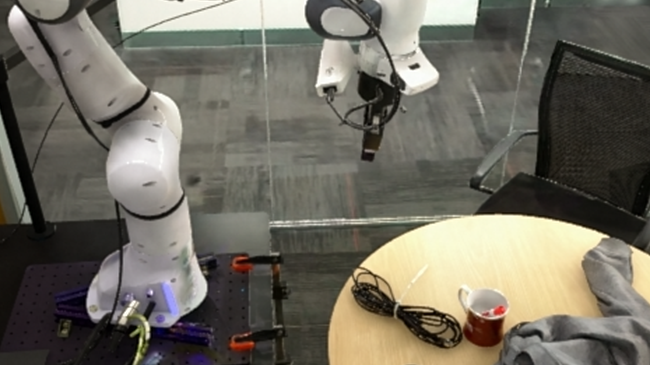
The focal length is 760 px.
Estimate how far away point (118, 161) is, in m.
1.169
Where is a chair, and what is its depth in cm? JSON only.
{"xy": [585, 95], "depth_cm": 246.1}
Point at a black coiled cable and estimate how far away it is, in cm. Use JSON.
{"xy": [371, 298], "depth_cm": 173.8}
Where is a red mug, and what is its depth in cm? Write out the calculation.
Pixel: (475, 302)
Edge pixels: (483, 288), (483, 346)
Span in pixels = 346 - 288 = 58 px
True span ≈ 12.7 cm
Depth = focal length · true span / span in pixels = 760 · 12.7 / 58 = 166.4 cm
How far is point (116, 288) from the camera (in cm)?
137.9
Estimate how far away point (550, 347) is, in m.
1.555
